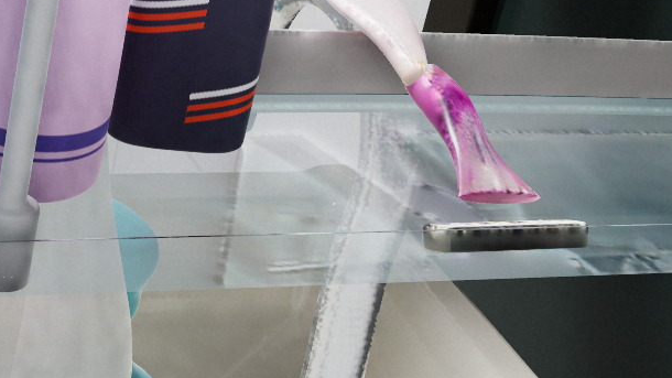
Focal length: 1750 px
Can you tell if point column 667, row 297 is closer to the camera than the razor near column 400, row 32? (Y/N) N.
the camera and point column 609, row 362 more than 2000 mm apart? (Y/N) N.
is point column 49, row 4 further away than 700 mm from cam
(Y/N) N.
Depth comparison between point column 111, row 56 and point column 604, row 46: which is farther? point column 604, row 46
I need to know if point column 607, row 325 is closer than 490 mm to the camera. (Y/N) N.
Work out how far point column 466, row 29 is from the camera's viewpoint. In millimeters, please. Leave out the unit. 1273
